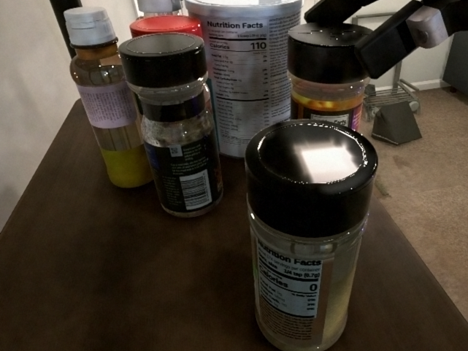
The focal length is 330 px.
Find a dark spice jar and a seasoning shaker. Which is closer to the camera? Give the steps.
Dark spice jar: at (181, 184), depth: about 24.1 cm
Seasoning shaker: at (320, 297), depth: about 14.9 cm
Compare the depths: 14.9 < 24.1
Answer: seasoning shaker
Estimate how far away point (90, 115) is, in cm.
25.4
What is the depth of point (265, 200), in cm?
12.4
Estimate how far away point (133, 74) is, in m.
0.197
